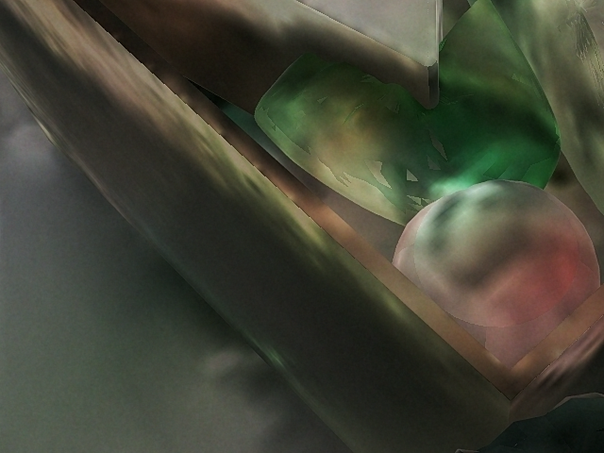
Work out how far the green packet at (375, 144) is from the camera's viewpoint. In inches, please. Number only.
10.5
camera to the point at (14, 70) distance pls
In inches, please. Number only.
19.7
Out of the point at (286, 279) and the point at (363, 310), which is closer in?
point at (363, 310)
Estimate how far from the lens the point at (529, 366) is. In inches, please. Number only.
9.0
